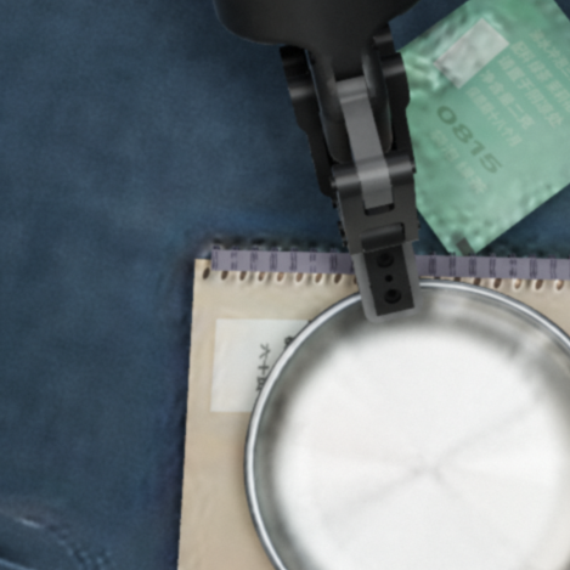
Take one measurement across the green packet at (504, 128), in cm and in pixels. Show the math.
Real size ≈ 8.3 cm
Opposite edges: (429, 28), (554, 194)
Size in pixels = √((554 - 429)² + (194 - 28)²) = 208 px
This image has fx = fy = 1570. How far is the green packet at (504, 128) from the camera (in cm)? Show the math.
Depth = focal length × real size / size in pixels = 1570 × 8.3 / 208 = 62.6 cm
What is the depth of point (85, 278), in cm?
62.9
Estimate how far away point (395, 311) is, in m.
0.57
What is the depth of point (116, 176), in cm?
63.5
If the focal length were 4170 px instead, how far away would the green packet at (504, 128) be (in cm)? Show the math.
Depth = focal length × real size / size in pixels = 4170 × 8.3 / 208 = 166.4 cm
